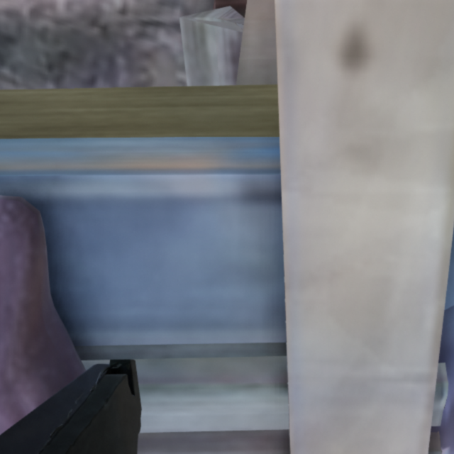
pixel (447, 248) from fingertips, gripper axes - 0.019 metres to the right, 0.000 metres up, 0.036 metres forward
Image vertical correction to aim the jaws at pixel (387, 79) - up
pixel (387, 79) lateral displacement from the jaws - 0.007 metres to the right
